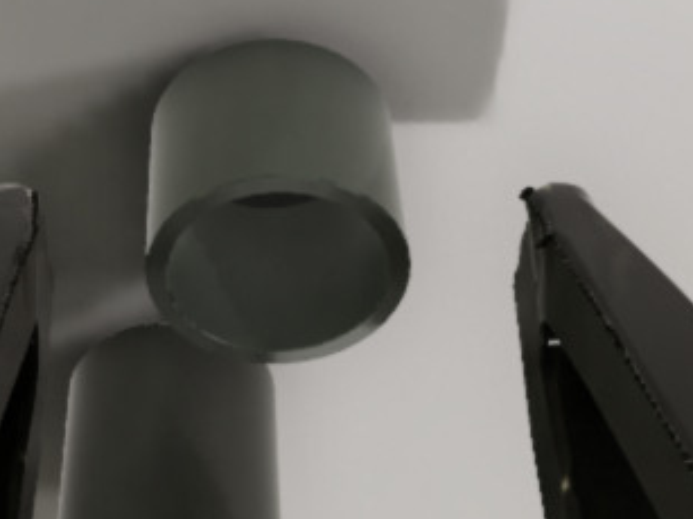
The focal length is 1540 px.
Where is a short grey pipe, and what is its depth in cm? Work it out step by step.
Pixel: (339, 258)
Edge pixels: (277, 38), (277, 363)
Size in pixels = 363 − 38 = 325 px
Actual size ≈ 3.3 cm
Depth = focal length × actual size ÷ size in pixels = 1540 × 3.3 ÷ 325 = 15.6 cm
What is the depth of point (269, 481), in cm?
17.6
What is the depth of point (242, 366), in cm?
18.5
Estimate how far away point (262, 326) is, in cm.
16.0
